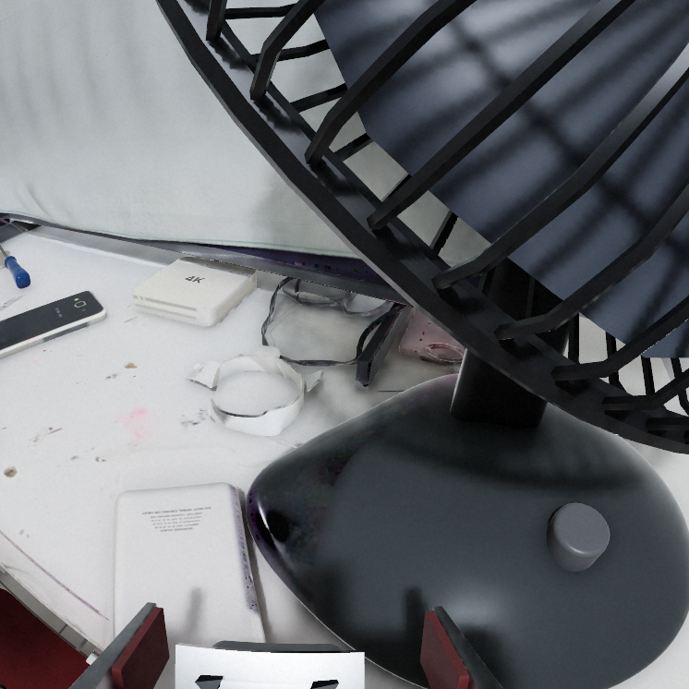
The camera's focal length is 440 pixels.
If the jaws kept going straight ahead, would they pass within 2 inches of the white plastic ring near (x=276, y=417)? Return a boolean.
False
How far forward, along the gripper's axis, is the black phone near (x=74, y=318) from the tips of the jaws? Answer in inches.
10.8 inches
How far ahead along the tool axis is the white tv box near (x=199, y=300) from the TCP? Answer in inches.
11.2 inches
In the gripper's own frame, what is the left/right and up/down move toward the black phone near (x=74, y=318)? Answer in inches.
Left: 9.4 inches, then up: 6.0 inches
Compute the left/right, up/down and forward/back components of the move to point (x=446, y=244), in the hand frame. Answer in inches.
Right: 4.6 inches, then up: 8.0 inches, then forward: 7.9 inches
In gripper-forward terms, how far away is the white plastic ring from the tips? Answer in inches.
6.9 inches
